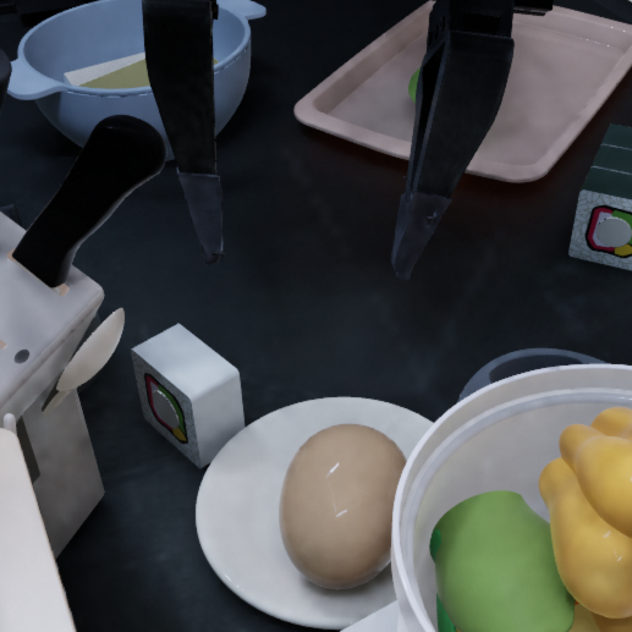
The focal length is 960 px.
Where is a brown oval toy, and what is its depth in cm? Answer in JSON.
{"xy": [356, 459], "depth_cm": 29.7}
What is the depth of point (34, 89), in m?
0.46
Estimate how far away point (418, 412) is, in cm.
37.6
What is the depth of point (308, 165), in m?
0.51
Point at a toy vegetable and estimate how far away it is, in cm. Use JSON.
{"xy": [628, 506], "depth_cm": 19.3}
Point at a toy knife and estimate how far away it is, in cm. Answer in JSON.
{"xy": [117, 146], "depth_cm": 22.8}
